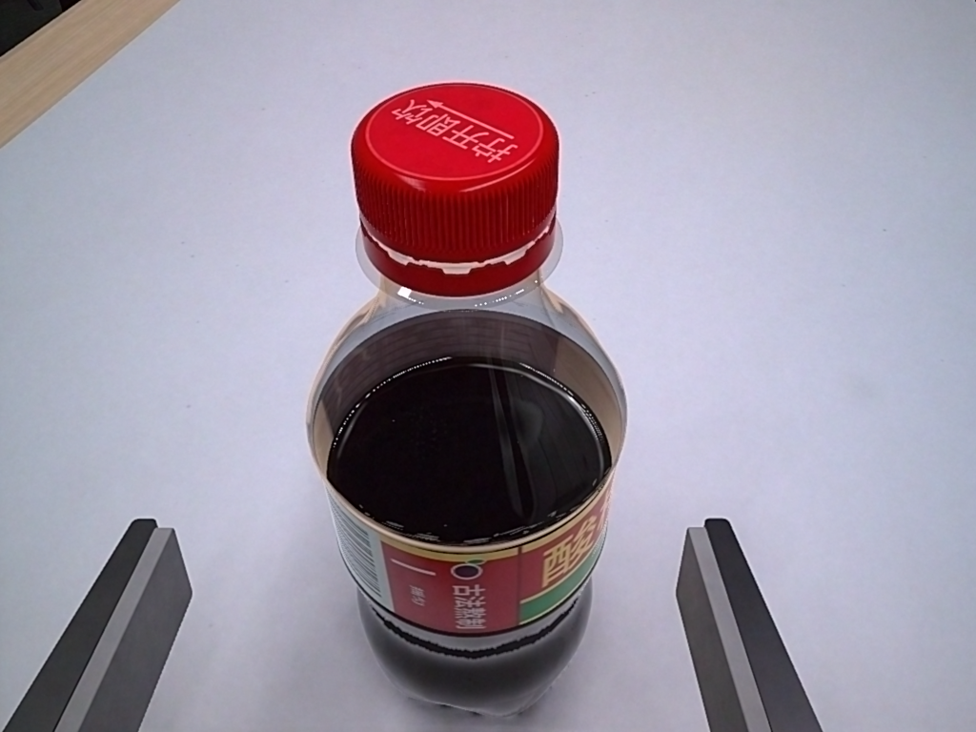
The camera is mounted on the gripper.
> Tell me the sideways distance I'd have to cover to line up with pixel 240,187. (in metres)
0.107 m left
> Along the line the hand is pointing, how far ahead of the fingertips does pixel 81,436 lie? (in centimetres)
about 11.9 cm
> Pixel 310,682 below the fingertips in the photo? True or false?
true
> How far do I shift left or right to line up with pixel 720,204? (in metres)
0.117 m right
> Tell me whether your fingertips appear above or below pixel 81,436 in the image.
below
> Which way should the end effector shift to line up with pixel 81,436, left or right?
left
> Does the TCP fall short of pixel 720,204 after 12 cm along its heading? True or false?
true
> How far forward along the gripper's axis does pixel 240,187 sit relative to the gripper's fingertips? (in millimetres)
about 262 mm
